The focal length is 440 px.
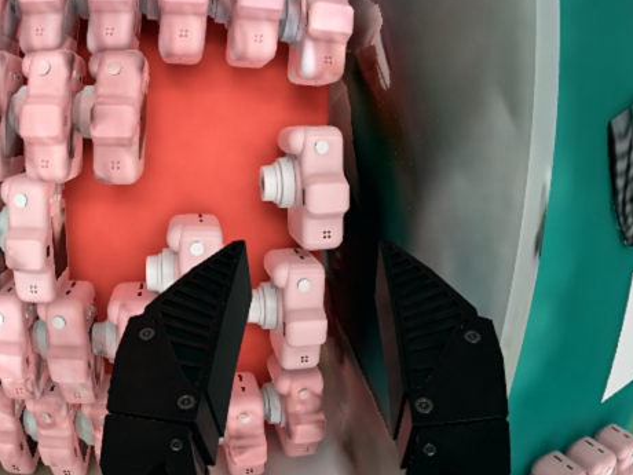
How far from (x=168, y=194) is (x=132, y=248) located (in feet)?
0.157

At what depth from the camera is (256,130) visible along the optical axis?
305 millimetres

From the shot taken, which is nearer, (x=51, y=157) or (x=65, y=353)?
(x=51, y=157)

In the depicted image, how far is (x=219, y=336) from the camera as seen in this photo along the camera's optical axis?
0.389ft

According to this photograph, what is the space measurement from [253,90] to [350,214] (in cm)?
11.4

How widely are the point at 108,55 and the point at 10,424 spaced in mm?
269

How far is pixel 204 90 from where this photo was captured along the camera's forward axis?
0.941 ft

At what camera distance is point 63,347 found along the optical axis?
0.248 meters

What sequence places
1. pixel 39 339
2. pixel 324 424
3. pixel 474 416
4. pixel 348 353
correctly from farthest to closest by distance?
pixel 348 353 → pixel 324 424 → pixel 39 339 → pixel 474 416

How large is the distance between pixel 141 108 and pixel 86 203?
8.9 cm

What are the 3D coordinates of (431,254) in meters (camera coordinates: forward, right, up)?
(0.241, 0.065, -0.010)

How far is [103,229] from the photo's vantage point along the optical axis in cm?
28.9

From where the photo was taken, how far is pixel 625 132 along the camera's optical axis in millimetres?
269

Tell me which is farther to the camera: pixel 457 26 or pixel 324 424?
pixel 324 424

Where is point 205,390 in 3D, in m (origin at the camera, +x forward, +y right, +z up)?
(0.103, -0.028, -0.039)

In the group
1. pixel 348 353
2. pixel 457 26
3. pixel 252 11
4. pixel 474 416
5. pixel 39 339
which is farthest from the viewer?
pixel 348 353

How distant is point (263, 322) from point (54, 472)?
0.214 m

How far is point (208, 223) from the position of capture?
10.64 inches

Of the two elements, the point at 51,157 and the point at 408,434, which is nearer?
the point at 408,434

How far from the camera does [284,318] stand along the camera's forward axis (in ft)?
0.953

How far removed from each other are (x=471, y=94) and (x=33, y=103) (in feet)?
0.783

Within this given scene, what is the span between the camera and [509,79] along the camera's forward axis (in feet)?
0.589

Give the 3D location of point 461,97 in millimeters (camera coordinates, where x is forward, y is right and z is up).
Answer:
(209, 75, 72)
